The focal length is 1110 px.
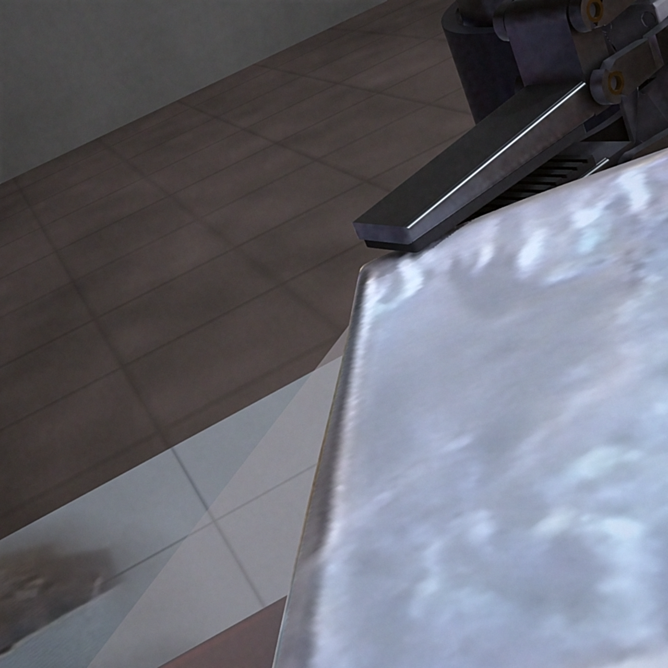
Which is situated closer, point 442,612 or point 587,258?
point 442,612

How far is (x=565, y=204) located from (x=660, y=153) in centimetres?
2.6

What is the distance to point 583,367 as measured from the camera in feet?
0.619

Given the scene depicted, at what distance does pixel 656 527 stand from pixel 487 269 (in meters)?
0.102

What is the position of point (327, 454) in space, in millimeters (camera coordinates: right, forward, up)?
(-1, 202, -22)

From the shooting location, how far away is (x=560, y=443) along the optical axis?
17.2cm

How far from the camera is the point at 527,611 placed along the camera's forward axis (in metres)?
0.144

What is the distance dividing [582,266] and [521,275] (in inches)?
0.54

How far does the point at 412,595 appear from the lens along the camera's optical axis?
0.513ft

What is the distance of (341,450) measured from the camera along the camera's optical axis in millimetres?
200

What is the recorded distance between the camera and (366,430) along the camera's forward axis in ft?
0.663

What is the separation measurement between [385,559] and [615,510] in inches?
1.37

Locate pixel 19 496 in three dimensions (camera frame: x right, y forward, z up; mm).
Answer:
(-594, 2107, -307)

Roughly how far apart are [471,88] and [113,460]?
1.676 metres

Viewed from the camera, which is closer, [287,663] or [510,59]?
[287,663]

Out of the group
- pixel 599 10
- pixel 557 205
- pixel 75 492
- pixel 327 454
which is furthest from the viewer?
pixel 75 492

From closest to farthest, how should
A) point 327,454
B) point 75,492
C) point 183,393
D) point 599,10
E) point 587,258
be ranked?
point 327,454, point 587,258, point 599,10, point 75,492, point 183,393

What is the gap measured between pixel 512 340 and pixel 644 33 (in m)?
0.134

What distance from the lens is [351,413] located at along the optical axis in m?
0.210

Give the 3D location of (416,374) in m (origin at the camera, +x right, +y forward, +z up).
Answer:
(0.016, 0.213, -0.008)

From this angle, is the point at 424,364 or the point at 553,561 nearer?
the point at 553,561

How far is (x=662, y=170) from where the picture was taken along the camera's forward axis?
0.246 m

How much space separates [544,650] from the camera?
5.37 inches
